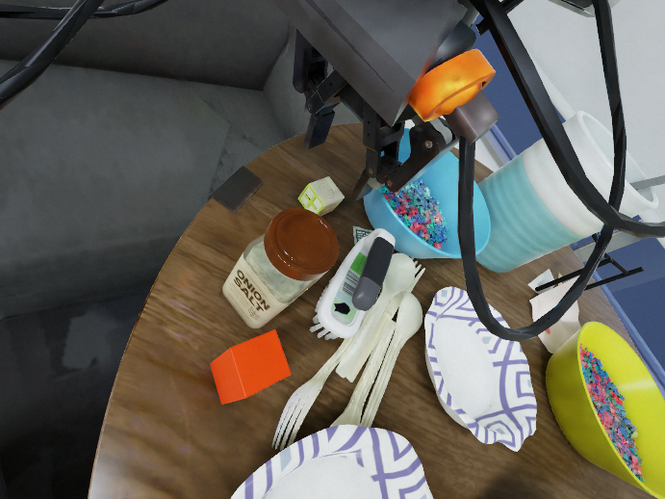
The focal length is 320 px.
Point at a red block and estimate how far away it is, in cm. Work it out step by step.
Location: (235, 382)
Edge pixels: (239, 343), (258, 391)
Size in the image = sqrt((258 - 239)^2 + (391 - 343)^2) = 52 px
Actual size ≈ 2.9 cm
Distance = focal length * actual size / size in the image = 320 * 2.9 / 52 = 17.8 cm
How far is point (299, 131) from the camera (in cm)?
120.4
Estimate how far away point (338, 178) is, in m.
0.388
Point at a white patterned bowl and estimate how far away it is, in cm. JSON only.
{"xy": [464, 364], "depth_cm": 34.9}
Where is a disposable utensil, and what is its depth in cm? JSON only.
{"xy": [367, 379], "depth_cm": 28.0}
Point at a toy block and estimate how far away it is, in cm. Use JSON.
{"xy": [319, 190], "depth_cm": 32.5}
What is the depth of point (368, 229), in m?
0.373
